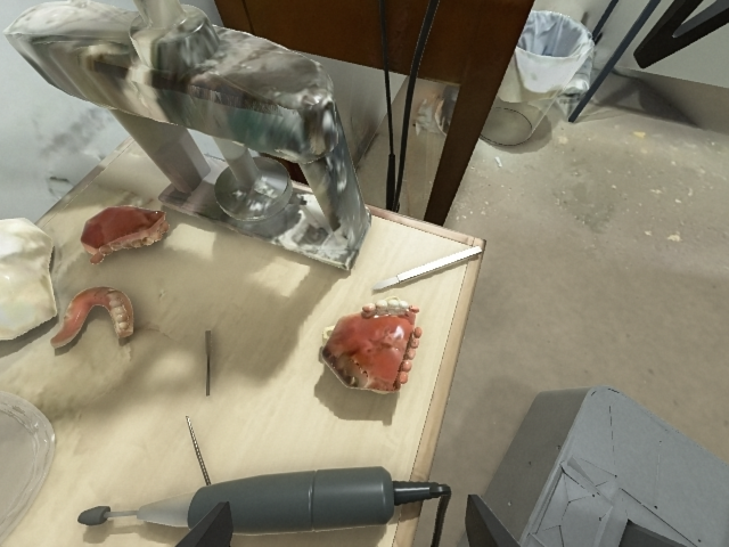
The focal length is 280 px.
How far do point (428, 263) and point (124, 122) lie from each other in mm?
228

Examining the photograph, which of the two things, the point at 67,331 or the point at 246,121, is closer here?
the point at 246,121

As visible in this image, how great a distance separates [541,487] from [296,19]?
0.80 meters

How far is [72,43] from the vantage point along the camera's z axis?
137mm

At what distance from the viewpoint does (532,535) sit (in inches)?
17.70

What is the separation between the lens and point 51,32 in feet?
0.47

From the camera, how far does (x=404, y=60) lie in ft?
1.11

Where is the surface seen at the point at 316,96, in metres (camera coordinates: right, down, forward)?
(-0.020, -0.076, 0.121)

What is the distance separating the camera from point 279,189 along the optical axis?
0.21 m

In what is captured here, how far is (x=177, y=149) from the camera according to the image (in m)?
0.22

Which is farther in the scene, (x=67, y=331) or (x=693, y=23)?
(x=67, y=331)

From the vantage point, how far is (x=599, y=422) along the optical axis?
1.692 ft

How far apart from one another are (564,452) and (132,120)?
2.382 ft

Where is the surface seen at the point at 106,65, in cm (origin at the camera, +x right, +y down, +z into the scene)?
(-12.1, -9.8, 13.4)

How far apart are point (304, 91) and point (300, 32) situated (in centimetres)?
33.3

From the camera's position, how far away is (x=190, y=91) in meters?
0.13

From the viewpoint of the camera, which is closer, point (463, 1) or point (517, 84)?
point (463, 1)
